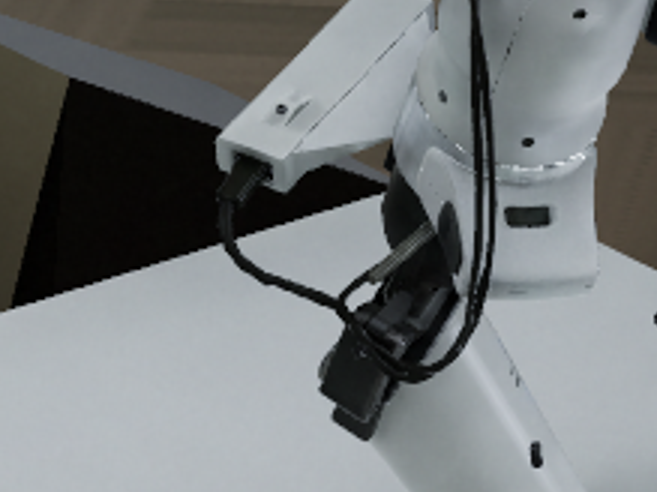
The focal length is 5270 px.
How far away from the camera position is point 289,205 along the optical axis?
4217mm

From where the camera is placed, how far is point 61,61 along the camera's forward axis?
13.559 feet

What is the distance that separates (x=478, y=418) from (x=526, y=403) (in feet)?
0.11

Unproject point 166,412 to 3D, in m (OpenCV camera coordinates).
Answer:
(-0.088, 0.091, 2.869)

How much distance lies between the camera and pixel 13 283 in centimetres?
406.4

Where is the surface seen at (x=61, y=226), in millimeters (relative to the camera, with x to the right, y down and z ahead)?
(-207, -15, 4077)

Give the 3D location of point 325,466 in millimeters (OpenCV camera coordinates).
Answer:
(-2, 117, 2800)

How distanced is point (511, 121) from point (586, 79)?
0.141ft

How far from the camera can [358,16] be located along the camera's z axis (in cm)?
245.5

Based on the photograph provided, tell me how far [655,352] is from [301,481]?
24.5 cm

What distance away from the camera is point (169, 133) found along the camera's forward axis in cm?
410.8

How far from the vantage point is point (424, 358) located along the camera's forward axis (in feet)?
8.12

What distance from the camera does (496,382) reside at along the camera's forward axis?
8.251ft

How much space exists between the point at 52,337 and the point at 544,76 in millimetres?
716

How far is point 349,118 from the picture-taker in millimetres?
2410

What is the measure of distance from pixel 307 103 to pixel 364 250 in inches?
25.88

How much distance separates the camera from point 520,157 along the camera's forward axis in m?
2.35

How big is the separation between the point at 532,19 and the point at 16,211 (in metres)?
1.80
